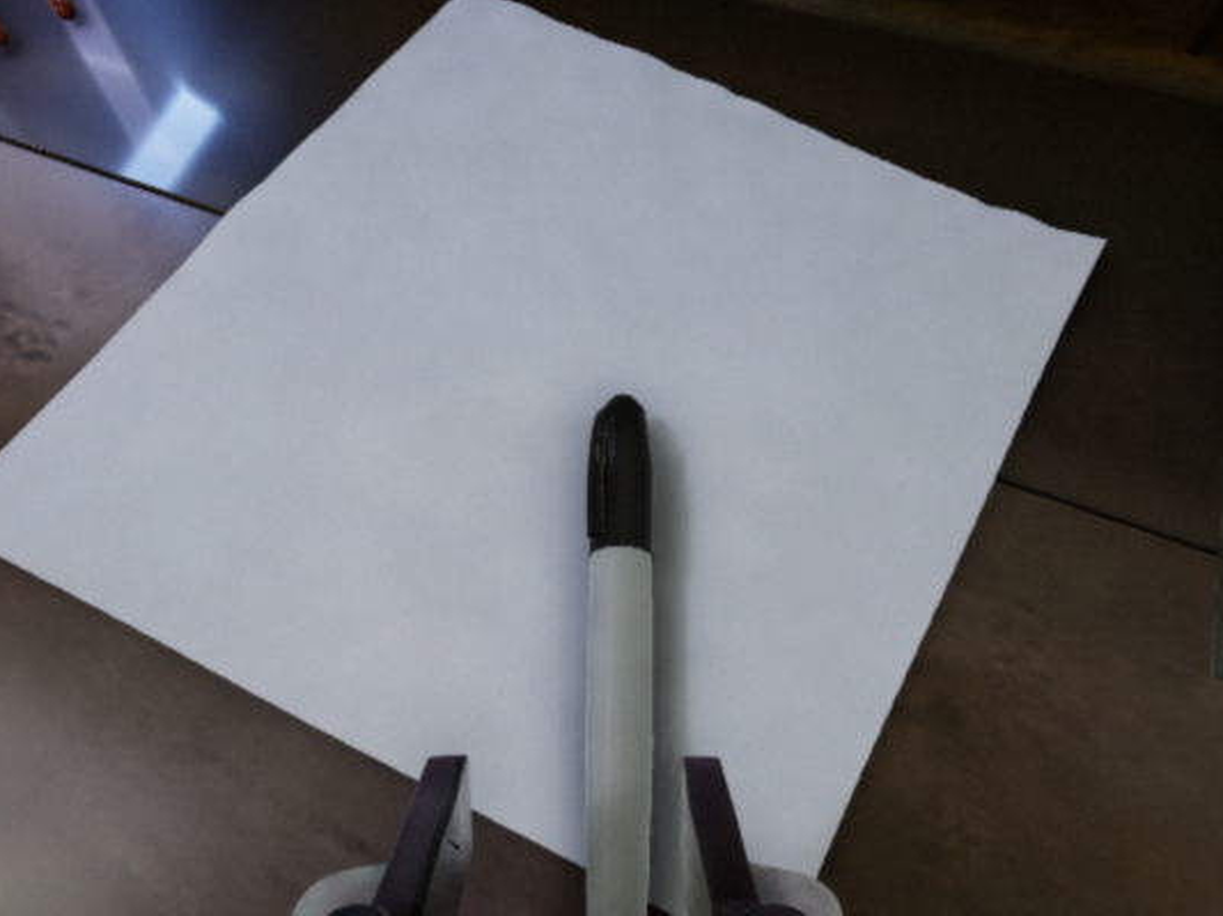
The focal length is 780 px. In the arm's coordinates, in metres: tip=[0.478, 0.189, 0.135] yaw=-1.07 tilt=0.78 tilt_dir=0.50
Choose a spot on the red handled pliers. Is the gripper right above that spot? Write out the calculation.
Red handled pliers: pixel (1, 37)
Going straight down, the gripper lands at: (580, 829)
Offset right in the picture ≈ -0.256 m
Offset up in the picture ≈ 0.312 m
Picture right, in the arm's axes = (cos(yaw), sin(yaw)) = (cos(-1.07), sin(-1.07)) = (0.480, -0.877)
Picture up, in the arm's axes = (-sin(yaw), cos(yaw)) = (0.877, 0.480)
Move = offset right × picture right + offset up × picture up = -0.256 × (0.480, -0.877) + 0.312 × (0.877, 0.480) = (0.151, 0.374) m
Target = tip + move = (0.478, 0.189) + (0.151, 0.374) = (0.629, 0.563) m
Length of the move = √(0.151² + 0.374²) = 0.403 m
Lined up (within 0.02 m)? 0.403 ≥ 0.02, so no
